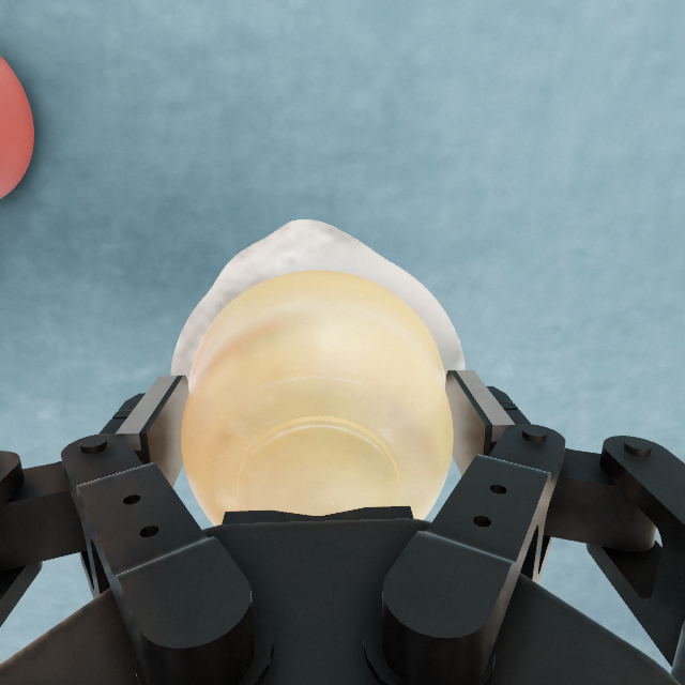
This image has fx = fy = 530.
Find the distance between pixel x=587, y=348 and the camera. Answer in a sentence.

Pixel x=587, y=348 sits 32.4 centimetres from the camera.

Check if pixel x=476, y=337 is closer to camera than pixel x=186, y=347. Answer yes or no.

No.

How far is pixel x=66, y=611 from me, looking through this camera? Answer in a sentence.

The camera depth at pixel x=66, y=611 is 37.0 centimetres.

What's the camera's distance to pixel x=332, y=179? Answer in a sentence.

The photo places pixel x=332, y=179 at a depth of 28.7 centimetres.

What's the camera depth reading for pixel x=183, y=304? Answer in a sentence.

The camera depth at pixel x=183, y=304 is 30.5 centimetres.

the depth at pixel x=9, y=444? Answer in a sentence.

Measured from the camera, pixel x=9, y=444 is 32.8 centimetres away.

